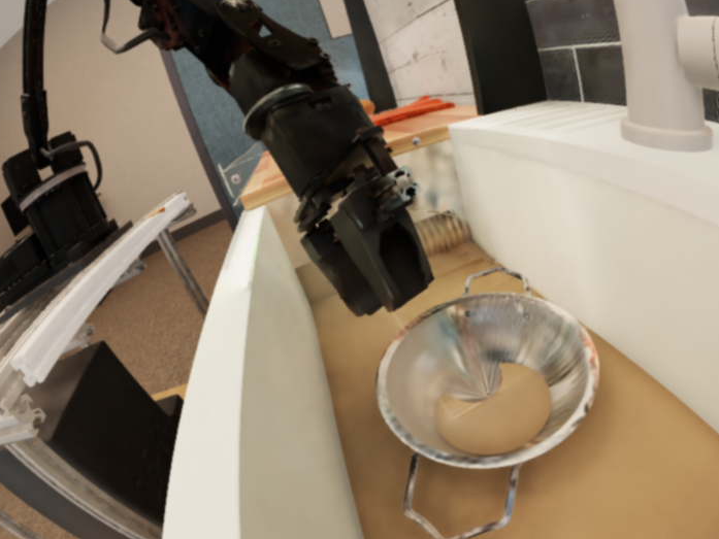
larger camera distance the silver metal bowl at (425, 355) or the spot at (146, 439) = The spot at (146, 439)
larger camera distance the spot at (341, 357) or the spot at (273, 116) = The spot at (341, 357)
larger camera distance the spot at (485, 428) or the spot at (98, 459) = The spot at (98, 459)
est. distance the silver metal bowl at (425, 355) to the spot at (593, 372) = 9cm
